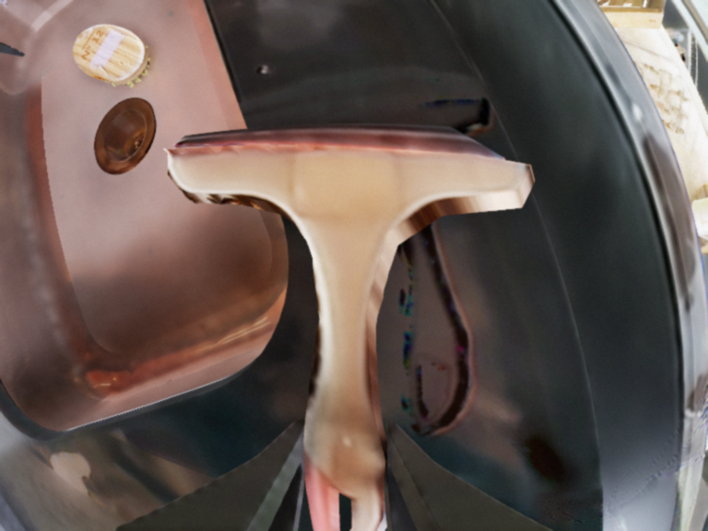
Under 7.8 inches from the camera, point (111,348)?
no
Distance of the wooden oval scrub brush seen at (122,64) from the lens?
Roughly 10 inches.
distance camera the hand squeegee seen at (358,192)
Maybe 4 inches.
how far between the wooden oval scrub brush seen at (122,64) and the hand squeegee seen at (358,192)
About 13 inches, straight-line.
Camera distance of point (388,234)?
The depth is 4 inches.
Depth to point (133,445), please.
6 inches or so.
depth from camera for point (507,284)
Somewhere near 6 inches.
